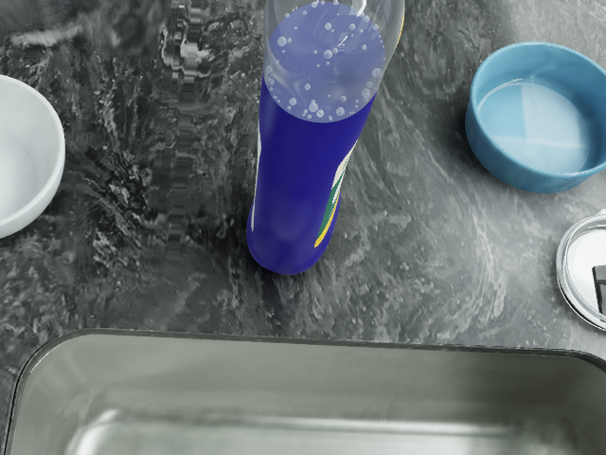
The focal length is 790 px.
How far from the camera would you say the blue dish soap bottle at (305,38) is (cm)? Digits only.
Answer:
33.0
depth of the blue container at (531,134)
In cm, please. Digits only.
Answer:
59.6
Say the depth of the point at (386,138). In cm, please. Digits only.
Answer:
58.6
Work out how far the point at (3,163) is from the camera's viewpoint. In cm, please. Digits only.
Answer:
53.7
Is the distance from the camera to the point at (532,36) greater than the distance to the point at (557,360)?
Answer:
yes
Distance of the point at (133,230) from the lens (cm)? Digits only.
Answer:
53.2
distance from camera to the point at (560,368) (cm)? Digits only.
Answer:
56.0
